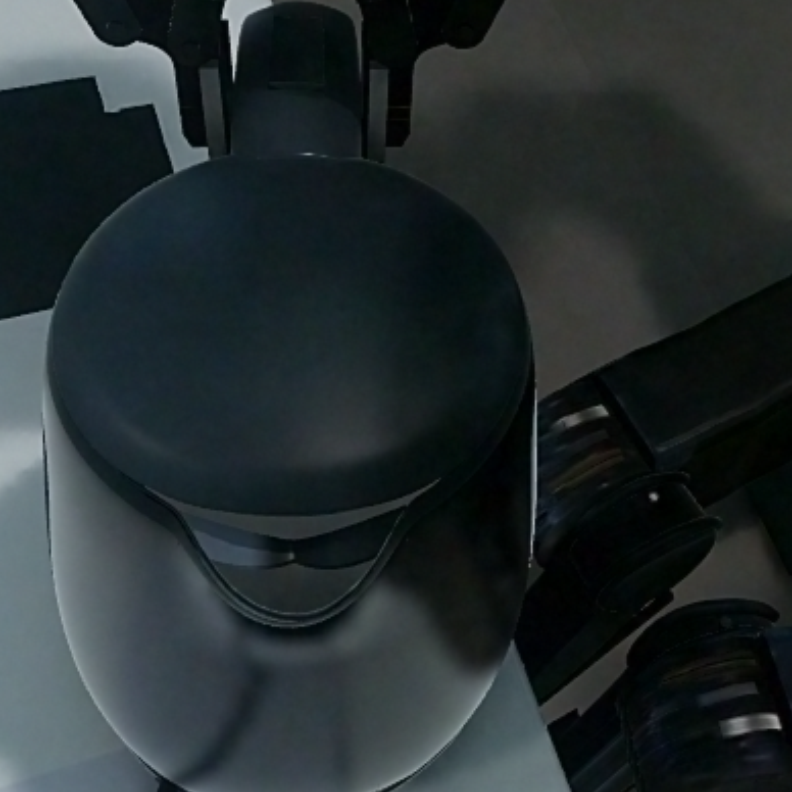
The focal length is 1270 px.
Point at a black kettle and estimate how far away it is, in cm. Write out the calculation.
Position in the image: (286, 419)
Endpoints: (42, 406), (536, 406)
Span in pixels = 536 − 42 = 494 px
Physical span ≈ 11.7 cm
Depth = focal length × physical span ÷ span in pixels = 1270 × 11.7 ÷ 494 = 30.1 cm
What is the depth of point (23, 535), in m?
0.485
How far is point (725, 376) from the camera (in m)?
0.820
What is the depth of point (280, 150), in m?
0.332
